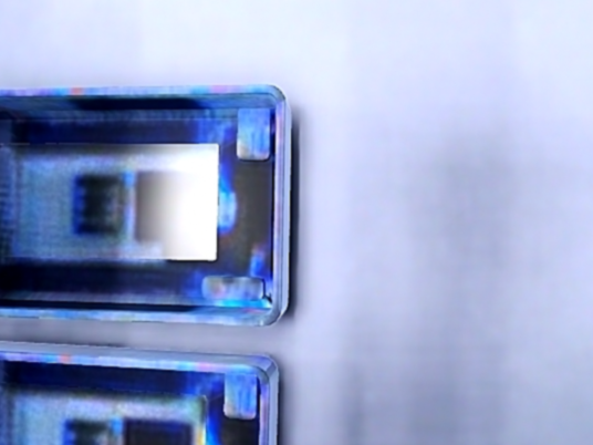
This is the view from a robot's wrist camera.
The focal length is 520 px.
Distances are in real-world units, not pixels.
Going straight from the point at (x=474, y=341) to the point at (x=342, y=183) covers 6.6 centimeters.
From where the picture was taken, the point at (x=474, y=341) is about 16.6 centimeters away.
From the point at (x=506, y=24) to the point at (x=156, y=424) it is 17.5 centimeters.
